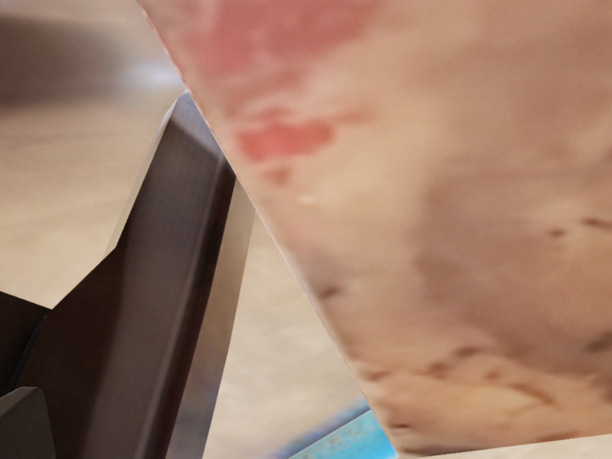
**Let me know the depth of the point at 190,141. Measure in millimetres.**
274 mm

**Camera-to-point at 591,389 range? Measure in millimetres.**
324 mm

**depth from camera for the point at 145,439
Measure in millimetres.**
211 mm

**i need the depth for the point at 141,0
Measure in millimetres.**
193 mm

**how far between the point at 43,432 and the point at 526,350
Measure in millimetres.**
221 mm

